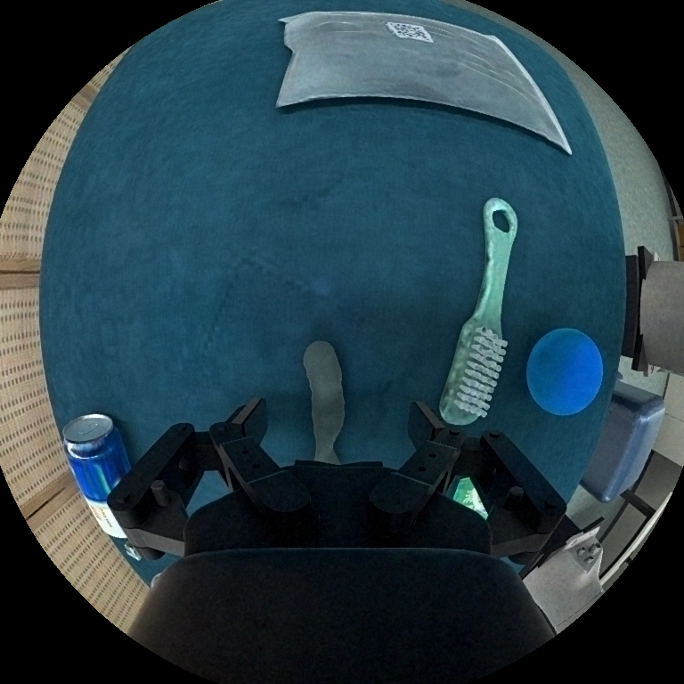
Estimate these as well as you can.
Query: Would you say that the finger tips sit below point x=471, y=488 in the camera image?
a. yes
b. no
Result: b
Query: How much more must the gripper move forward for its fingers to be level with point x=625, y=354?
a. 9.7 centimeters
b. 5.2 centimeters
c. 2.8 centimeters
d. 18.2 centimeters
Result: c
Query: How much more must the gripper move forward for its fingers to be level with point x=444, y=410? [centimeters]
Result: 0.8 centimeters
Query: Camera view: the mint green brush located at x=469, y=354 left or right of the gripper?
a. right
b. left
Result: a
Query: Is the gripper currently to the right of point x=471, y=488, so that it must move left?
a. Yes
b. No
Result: b
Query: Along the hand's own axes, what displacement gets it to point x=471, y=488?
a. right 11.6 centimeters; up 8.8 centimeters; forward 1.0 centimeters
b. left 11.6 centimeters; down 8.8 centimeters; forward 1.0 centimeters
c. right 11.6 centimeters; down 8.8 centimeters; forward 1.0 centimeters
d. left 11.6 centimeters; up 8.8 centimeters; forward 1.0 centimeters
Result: c
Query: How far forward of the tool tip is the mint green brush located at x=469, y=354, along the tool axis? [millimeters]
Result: 7 millimeters
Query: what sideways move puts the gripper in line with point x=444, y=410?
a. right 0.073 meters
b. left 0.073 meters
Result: a
